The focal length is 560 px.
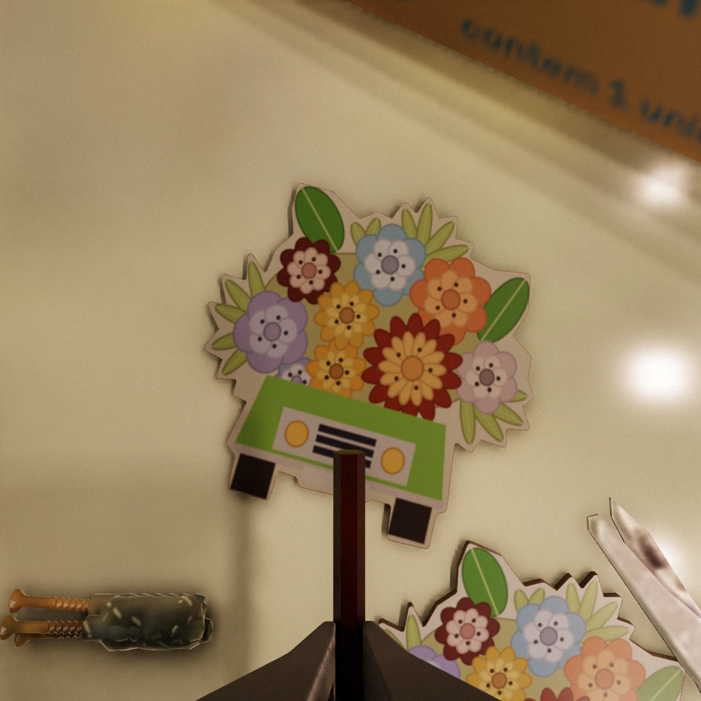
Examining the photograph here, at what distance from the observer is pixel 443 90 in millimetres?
192

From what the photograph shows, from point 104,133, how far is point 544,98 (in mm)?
150

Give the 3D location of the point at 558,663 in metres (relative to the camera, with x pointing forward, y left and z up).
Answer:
(0.188, -0.069, -0.105)

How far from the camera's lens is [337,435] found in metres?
0.188

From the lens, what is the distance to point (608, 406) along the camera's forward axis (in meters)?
0.192

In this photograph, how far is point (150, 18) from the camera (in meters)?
0.192

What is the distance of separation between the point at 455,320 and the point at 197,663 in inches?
5.75

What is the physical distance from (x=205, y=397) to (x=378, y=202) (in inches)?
3.50

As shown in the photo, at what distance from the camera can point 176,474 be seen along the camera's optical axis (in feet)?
0.631

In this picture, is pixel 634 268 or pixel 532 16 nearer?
pixel 532 16

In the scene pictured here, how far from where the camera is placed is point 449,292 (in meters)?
0.188

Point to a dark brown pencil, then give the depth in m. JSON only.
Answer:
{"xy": [351, 644], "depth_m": 0.130}

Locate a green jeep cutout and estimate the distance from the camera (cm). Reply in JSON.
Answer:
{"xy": [409, 363], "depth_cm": 18.8}

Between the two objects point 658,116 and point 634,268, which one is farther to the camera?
point 634,268

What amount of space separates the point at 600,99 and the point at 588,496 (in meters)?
0.125

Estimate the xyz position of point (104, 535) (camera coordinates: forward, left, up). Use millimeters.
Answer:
(192, 84, -63)

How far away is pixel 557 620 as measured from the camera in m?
0.188

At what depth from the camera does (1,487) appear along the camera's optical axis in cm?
19.3
